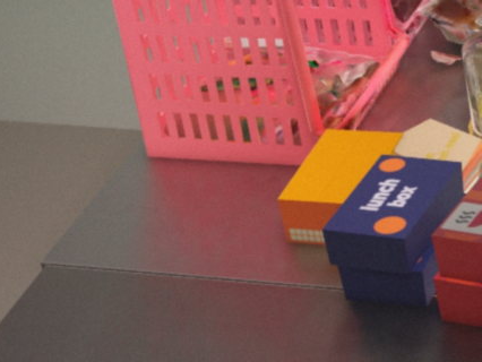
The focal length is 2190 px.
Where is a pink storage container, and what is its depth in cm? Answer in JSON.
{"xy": [325, 101], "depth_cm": 307.3}
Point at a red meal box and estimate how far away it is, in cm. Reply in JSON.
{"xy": [463, 294], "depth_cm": 258.0}
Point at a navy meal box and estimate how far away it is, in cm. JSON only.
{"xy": [381, 287], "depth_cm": 266.3}
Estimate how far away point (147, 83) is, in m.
3.037
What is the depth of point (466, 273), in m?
2.567
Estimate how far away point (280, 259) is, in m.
2.806
